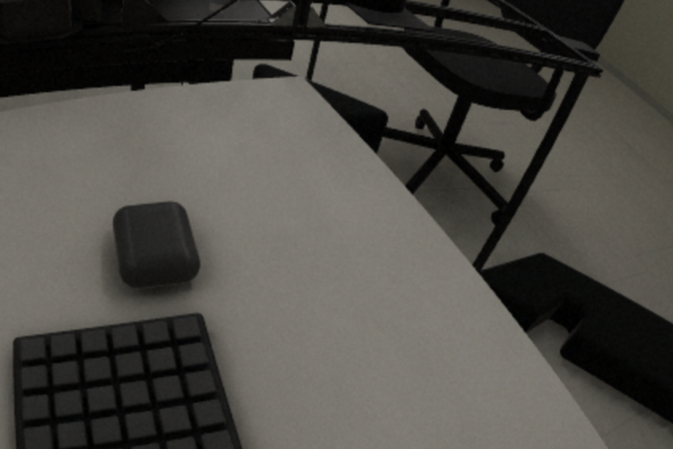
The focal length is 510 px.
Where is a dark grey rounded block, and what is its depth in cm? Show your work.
Pixel: (142, 261)
Opposite edges: (116, 249), (193, 239)
Size in the image = sqrt((193 - 116)^2 + (249 - 239)^2) = 78 px
True size: about 5.3 cm
Distance from the camera = focal length * true size / size in the image = 510 * 5.3 / 78 = 34.7 cm
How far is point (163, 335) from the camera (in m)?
0.29
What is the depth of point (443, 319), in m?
0.36
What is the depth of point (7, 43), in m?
0.46
